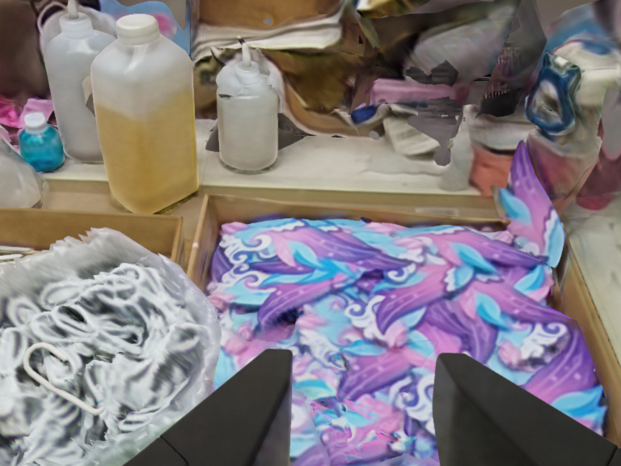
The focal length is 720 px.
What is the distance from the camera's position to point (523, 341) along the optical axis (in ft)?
2.082

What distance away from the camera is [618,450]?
73 mm

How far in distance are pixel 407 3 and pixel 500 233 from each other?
25.9 centimetres

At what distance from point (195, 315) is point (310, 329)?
0.656 ft

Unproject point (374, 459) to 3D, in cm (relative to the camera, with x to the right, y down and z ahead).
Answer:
(5.1, 18.0, 57.2)

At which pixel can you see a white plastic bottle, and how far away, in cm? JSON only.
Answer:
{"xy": [250, 150], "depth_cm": 86.5}

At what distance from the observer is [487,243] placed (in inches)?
29.00

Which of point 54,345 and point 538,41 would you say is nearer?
point 54,345

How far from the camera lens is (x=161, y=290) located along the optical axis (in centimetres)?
47.6

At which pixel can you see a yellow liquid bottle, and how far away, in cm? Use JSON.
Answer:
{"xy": [158, 94], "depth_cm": 72.4}

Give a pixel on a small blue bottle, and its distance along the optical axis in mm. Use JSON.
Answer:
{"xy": [48, 145], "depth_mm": 852}

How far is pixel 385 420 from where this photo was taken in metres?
0.591

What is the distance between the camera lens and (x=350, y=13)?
0.826 meters

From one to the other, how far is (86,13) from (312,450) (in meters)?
0.576

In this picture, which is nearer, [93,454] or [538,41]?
[93,454]

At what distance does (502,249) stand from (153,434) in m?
0.444

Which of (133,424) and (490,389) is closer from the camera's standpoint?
(490,389)

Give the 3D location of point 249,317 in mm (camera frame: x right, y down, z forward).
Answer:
(-57, 78, 665)

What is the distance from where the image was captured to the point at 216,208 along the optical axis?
0.766 m

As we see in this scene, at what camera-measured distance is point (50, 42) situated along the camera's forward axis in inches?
32.44
